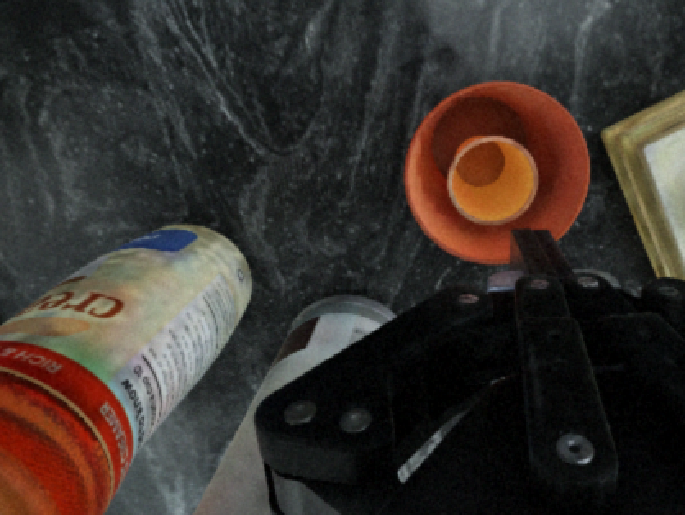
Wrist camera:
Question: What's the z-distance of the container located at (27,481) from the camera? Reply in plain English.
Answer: Seen from the camera, the container located at (27,481) lies at a depth of 161 mm.

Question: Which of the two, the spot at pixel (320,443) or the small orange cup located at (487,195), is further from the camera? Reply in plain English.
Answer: Between the spot at pixel (320,443) and the small orange cup located at (487,195), the greater distance from the camera belongs to the small orange cup located at (487,195).

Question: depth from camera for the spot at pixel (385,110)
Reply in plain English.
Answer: The camera is separated from the spot at pixel (385,110) by 269 mm.

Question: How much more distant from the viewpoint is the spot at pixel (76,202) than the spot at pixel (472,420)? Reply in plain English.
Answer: The distance from the camera to the spot at pixel (76,202) exceeds that to the spot at pixel (472,420) by 236 mm.

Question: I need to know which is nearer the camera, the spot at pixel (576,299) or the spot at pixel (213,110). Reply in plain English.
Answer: Between the spot at pixel (576,299) and the spot at pixel (213,110), the one that comes first in depth is the spot at pixel (576,299).

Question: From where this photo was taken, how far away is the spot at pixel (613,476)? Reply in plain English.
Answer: The spot at pixel (613,476) is at a depth of 64 mm.

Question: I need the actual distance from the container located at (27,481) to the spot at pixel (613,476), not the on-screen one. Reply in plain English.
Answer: The direct distance between the container located at (27,481) and the spot at pixel (613,476) works out to 154 mm.

